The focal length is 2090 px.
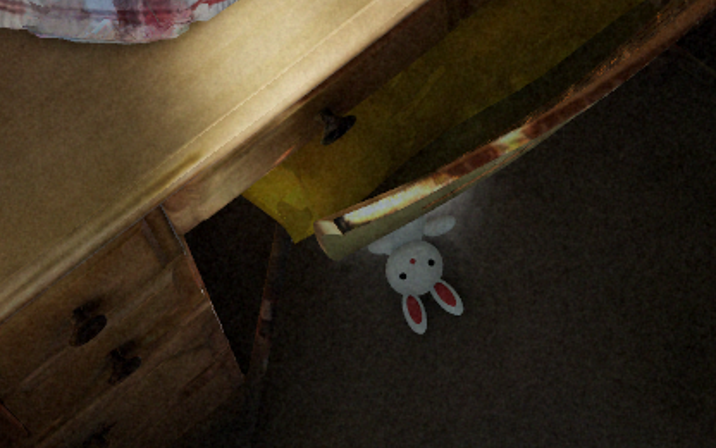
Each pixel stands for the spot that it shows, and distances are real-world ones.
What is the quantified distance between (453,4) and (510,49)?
0.15 metres

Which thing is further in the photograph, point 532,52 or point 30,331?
point 532,52

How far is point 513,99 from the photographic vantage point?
1.70m

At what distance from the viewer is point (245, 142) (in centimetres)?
141.3

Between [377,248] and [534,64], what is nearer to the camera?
[534,64]

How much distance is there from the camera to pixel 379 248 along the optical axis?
6.697 ft

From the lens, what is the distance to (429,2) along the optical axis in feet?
4.71

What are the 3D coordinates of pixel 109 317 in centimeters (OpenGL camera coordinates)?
(-18.4, -7.0, -154.1)

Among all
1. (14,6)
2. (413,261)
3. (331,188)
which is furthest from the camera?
(413,261)

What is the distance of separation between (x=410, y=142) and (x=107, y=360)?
0.29 meters

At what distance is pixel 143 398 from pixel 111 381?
0.16 m

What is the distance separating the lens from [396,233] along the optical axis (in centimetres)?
204.0

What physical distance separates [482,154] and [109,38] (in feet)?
0.87

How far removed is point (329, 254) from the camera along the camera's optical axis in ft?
5.20

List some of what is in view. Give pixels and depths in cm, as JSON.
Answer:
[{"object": "toy rabbit", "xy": [413, 269], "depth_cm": 202.6}]

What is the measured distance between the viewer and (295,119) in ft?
4.71

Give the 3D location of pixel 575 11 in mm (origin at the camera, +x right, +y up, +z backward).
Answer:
(171, 167, -1639)

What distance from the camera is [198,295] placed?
1654 mm
